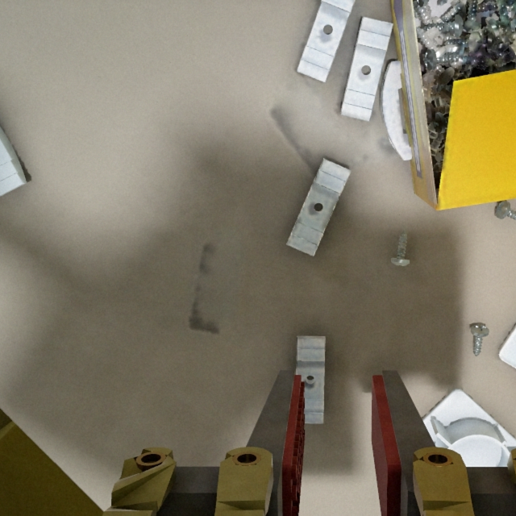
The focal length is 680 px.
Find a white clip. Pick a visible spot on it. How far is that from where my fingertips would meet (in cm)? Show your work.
Where the fingertips would meet: pixel (338, 411), depth ≈ 20.3 cm
White clip: pixel (356, 98), depth ≈ 21.0 cm
Ahead = object depth − fingertip depth = 21.0 − 20.3 = 0.7 cm
Right of the fingertips ≈ 0.6 cm
Down from the fingertips ≈ -9.5 cm
Straight-line distance = √(ahead² + right² + down²) = √(0.7² + 0.6² + (-9.5)²) = 9.5 cm
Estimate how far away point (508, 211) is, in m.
0.22
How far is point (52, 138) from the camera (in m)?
0.22
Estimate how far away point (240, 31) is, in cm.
21.2
